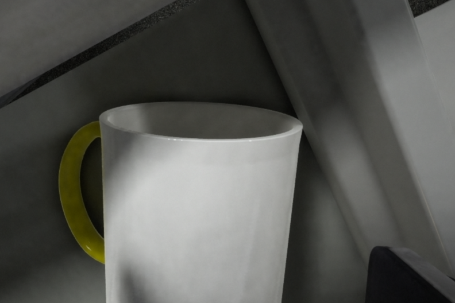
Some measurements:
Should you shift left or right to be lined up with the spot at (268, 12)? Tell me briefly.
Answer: Should be right.
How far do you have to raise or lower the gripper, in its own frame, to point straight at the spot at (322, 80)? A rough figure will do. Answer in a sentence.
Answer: You'd move 2 inches up.
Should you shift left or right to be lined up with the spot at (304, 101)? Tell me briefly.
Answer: Should be right.
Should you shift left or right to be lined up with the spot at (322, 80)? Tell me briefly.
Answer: Should be right.
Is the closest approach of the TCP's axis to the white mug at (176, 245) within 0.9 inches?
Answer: Yes.
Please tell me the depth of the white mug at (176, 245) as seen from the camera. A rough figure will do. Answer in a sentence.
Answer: The depth is 5 inches.
